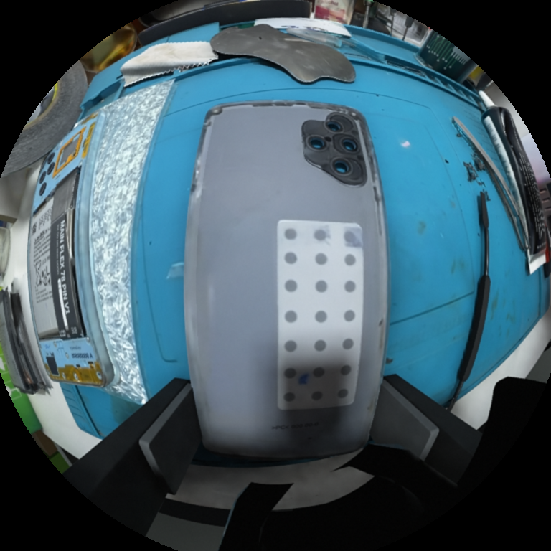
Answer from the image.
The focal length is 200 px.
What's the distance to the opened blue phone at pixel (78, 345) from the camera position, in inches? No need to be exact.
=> 2 inches
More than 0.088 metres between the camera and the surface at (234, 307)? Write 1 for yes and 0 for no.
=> 0
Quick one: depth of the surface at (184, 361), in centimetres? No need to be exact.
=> 7 centimetres
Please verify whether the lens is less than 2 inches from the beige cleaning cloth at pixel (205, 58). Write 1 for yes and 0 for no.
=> 0
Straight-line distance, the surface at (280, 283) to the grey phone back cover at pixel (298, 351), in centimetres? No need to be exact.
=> 2 centimetres
